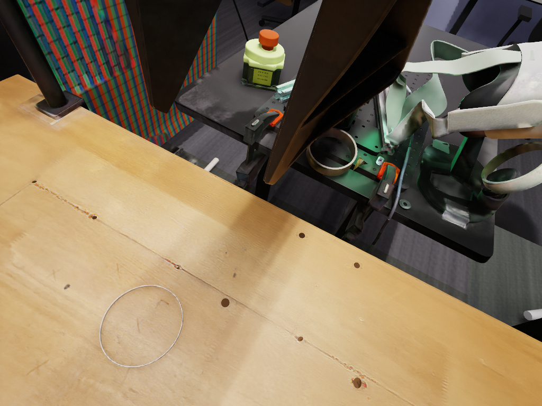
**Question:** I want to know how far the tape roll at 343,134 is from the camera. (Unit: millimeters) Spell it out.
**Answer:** Four hundred eighty-two millimetres

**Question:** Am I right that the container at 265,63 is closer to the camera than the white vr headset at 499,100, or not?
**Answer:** Nope

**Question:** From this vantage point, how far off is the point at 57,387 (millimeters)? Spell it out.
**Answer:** Two hundred forty-seven millimetres

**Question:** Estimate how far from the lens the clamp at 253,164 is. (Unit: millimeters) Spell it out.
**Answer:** Five hundred twenty-one millimetres

